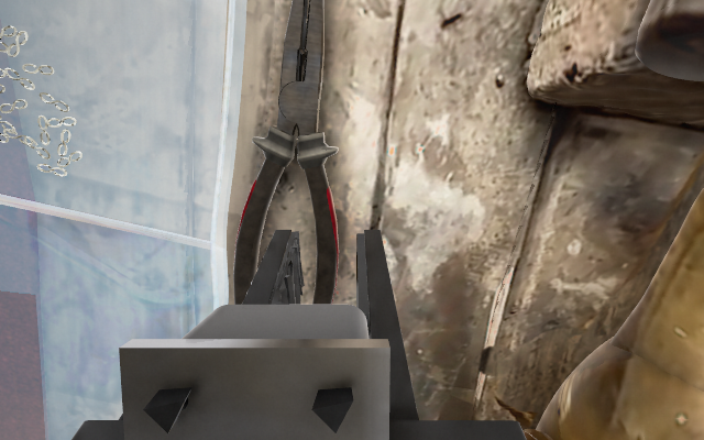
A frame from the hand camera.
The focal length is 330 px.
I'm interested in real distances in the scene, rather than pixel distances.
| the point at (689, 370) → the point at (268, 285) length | 150 mm |
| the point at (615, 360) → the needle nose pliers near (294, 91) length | 180 mm |
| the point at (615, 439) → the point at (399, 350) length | 104 mm |
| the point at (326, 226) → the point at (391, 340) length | 88 mm |
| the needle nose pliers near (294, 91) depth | 151 mm |
